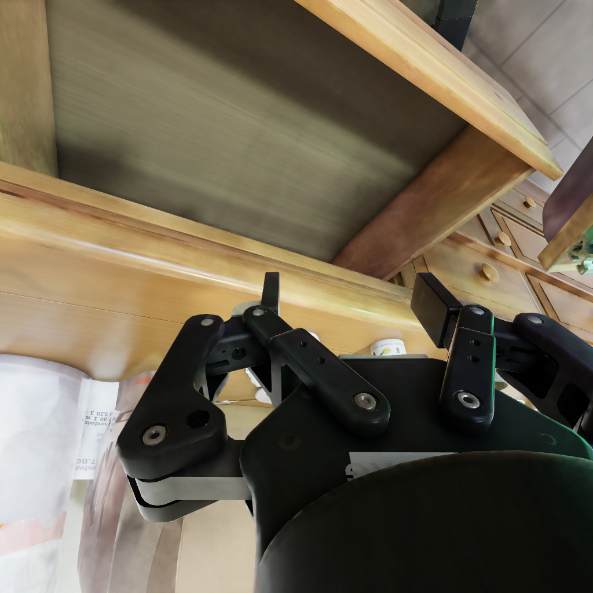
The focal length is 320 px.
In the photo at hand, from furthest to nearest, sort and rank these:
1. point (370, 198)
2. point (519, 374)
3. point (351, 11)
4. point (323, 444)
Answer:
point (370, 198) → point (351, 11) → point (519, 374) → point (323, 444)

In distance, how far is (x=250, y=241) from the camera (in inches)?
15.05

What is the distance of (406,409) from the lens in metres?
0.083

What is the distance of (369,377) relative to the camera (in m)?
0.094

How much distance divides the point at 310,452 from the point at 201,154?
45.6cm

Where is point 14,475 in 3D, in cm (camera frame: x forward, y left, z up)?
(32.3, 28.4, -18.0)

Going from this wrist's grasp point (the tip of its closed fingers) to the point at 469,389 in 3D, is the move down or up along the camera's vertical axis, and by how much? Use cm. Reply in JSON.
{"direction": "down", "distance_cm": 3.1}

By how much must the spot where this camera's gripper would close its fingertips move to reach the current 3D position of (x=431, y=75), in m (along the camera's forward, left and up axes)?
(0.072, -0.078, 0.162)

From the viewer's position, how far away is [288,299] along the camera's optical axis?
0.305 meters

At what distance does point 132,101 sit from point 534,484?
47.7 cm

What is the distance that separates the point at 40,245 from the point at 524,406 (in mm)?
282

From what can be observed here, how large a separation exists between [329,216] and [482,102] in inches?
11.71

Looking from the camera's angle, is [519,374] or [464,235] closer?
[519,374]

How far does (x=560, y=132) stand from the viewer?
1.127 meters

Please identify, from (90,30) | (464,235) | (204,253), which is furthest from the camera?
(464,235)

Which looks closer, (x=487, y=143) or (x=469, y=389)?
(x=469, y=389)

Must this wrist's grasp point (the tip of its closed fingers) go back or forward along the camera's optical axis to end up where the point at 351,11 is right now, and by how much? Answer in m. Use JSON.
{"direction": "forward", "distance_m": 0.040}

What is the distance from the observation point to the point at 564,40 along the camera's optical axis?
889 millimetres

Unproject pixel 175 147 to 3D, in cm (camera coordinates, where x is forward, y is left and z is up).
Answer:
(43.1, 16.3, 20.0)

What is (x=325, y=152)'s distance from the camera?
450 mm

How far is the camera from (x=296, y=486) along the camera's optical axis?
0.065 meters

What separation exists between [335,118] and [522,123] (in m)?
0.205

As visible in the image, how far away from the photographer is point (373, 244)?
1.811ft

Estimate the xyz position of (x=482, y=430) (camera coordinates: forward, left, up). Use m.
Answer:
(0.075, -0.043, -0.031)

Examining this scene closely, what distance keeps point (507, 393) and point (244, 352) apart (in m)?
0.745

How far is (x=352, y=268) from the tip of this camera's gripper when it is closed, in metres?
0.426

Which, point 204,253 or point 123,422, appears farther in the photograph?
point 123,422
